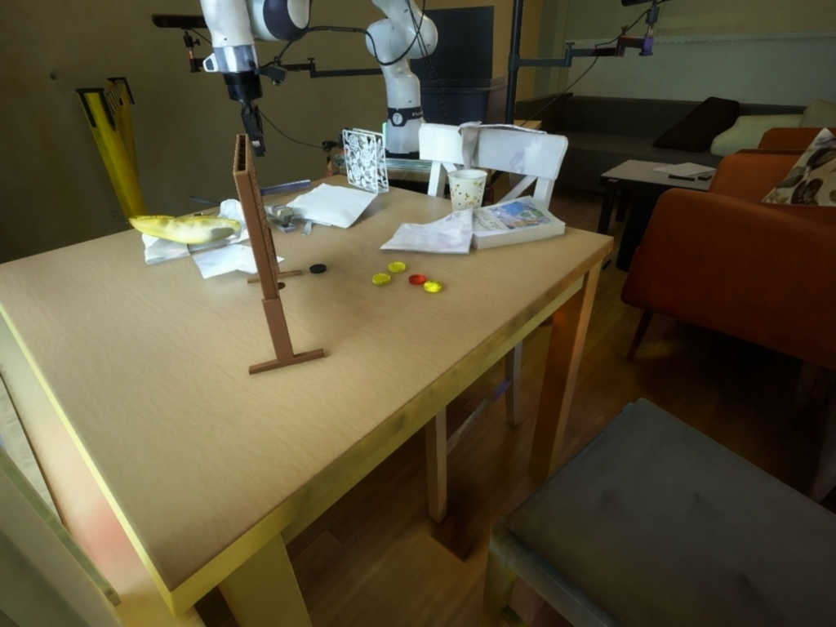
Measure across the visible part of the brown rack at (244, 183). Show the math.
True span ≈ 26.7 cm
Opposite edges: (235, 151), (287, 366)
Apparent span = √((287 − 235)² + (366 − 151)²) = 221 px
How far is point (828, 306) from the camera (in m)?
1.15
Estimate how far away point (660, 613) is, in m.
0.51
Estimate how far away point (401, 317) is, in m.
0.66
